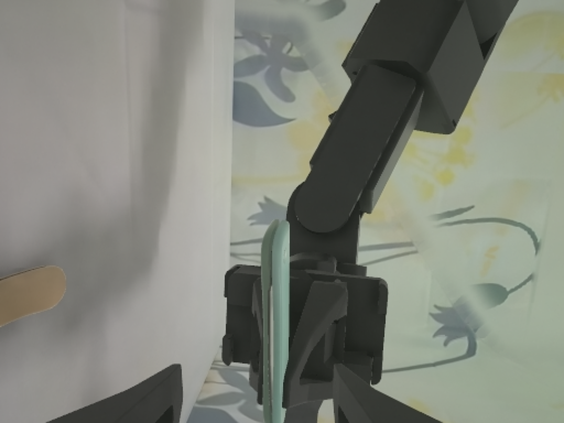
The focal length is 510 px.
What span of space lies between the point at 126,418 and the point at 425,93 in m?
0.38

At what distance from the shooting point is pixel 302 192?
397 mm

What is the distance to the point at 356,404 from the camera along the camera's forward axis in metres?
0.13

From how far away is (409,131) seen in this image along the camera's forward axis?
17.55 inches

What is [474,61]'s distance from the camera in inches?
18.19

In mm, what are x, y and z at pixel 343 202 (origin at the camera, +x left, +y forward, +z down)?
(-47, 390, -7)

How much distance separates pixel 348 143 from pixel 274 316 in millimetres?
222

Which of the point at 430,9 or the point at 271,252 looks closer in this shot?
the point at 271,252

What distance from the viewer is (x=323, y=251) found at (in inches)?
15.30

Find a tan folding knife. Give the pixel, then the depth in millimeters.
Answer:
(39, 283), 245 millimeters

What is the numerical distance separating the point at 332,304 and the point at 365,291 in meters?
0.05

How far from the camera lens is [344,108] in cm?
42.2

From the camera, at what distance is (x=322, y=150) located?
406 millimetres

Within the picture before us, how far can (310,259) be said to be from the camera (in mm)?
347

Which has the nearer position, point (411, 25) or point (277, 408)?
point (277, 408)

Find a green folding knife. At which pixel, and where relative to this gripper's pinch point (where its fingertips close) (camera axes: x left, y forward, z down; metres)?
(272,313), offset (-0.004, 0.038, -0.016)

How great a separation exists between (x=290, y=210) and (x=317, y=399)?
16.6cm

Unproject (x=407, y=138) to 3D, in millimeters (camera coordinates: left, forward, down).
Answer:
(-111, 452, -65)

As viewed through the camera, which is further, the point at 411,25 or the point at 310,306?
the point at 411,25
